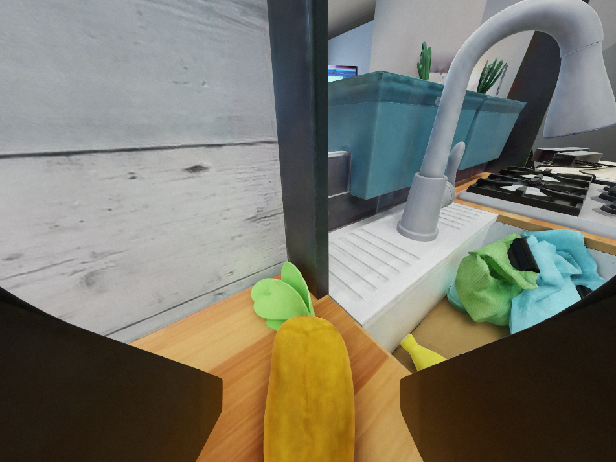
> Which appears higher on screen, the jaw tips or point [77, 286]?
point [77, 286]
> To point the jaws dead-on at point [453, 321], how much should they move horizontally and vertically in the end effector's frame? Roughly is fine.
right 17 cm; down 6 cm
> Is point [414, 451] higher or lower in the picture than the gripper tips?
lower
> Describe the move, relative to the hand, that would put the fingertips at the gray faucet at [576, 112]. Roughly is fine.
right 20 cm; up 15 cm; forward 8 cm
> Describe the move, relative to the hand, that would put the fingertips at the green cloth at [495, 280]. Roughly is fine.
right 20 cm; up 0 cm; forward 15 cm
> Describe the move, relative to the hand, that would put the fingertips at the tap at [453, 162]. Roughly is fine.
right 17 cm; up 14 cm; forward 18 cm
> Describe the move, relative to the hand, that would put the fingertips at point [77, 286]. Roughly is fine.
left 13 cm; up 3 cm; forward 4 cm
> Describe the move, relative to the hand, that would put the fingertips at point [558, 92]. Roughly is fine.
right 20 cm; up 17 cm; forward 9 cm
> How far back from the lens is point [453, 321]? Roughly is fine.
roughly 26 cm
